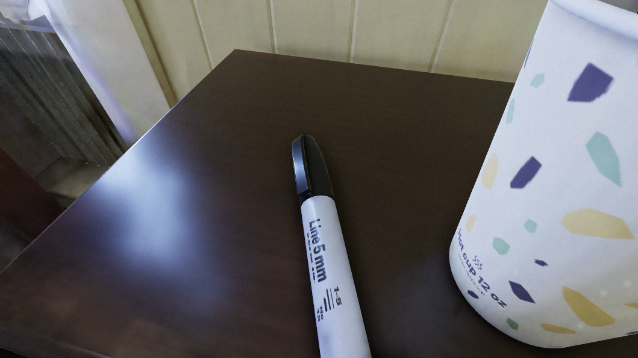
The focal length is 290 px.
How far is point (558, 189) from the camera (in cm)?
6.9
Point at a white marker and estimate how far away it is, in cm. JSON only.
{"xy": [334, 284], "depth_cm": 11.1}
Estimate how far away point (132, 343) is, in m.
0.113
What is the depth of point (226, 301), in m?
0.124
